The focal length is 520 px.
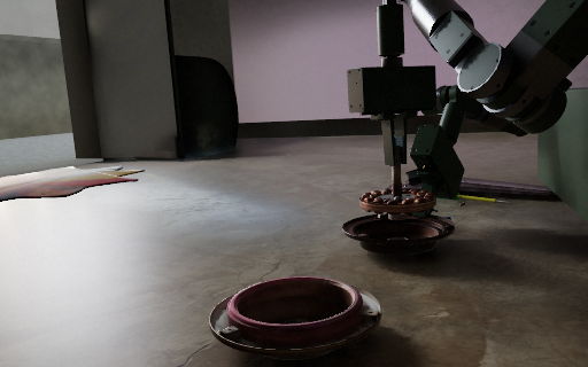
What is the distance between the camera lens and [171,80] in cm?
256.2

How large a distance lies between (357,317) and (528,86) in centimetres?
31.4

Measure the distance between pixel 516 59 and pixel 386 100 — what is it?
11.02 inches

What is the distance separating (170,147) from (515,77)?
2.253 meters

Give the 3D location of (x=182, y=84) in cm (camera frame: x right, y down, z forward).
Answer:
(-57.4, -50.9, 265.0)

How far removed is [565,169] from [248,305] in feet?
1.941

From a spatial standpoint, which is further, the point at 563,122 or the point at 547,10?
the point at 563,122

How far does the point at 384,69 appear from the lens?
0.831 meters

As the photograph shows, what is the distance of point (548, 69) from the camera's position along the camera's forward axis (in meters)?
0.561

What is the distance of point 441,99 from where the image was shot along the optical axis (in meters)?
1.088

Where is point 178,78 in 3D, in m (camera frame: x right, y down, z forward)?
(-0.591, -0.538, 2.645)

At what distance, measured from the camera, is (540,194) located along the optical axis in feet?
4.098

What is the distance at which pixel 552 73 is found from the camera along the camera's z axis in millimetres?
565

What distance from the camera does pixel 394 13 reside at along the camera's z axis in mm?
831

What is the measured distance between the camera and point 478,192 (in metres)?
1.305

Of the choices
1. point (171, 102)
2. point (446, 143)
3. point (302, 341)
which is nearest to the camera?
point (302, 341)

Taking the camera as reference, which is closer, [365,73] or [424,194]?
[365,73]
